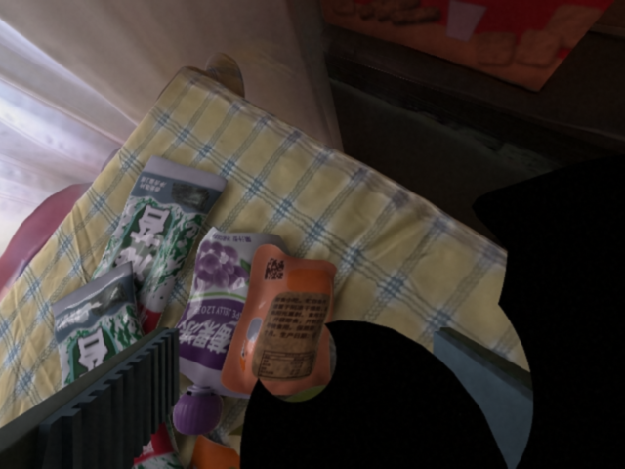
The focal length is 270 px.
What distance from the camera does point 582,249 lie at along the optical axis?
15 millimetres

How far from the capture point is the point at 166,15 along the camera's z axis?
0.270 meters

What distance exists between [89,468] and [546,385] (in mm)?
74

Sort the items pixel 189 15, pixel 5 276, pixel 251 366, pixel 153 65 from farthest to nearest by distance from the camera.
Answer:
pixel 5 276
pixel 189 15
pixel 153 65
pixel 251 366

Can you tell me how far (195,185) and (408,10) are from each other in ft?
1.147

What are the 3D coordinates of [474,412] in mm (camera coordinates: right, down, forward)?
(8, 9, 14)

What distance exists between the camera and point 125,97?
0.247 metres

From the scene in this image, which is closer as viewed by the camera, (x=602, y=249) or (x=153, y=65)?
(x=602, y=249)

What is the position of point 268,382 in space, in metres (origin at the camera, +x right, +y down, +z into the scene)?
(-0.026, 0.082, 0.150)

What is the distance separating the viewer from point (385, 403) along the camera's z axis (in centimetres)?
1.6

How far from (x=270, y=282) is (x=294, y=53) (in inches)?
13.22

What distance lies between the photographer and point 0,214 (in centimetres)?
38.2

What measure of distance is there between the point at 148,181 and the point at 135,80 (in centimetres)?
11.1

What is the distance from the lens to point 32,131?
0.312 m

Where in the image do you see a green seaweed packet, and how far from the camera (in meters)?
[169,201], 0.202 meters

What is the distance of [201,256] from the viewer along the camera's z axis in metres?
0.176

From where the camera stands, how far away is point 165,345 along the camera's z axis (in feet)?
0.265

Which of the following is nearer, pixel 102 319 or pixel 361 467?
pixel 361 467
